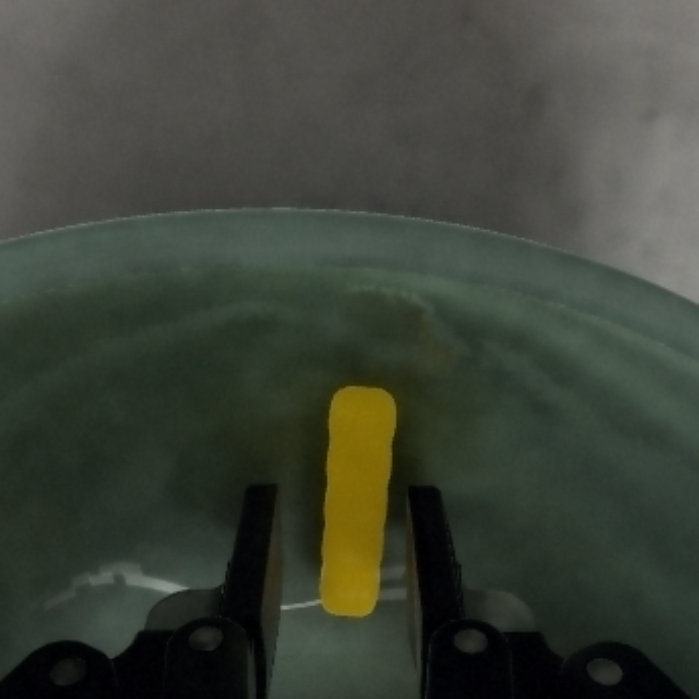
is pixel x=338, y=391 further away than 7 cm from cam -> yes
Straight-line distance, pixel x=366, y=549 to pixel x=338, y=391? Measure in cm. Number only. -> 3.2
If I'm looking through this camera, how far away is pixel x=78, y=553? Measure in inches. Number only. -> 6.5
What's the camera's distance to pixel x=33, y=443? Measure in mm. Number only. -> 149
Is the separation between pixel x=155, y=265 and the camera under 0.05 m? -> no
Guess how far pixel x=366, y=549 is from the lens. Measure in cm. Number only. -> 16.1
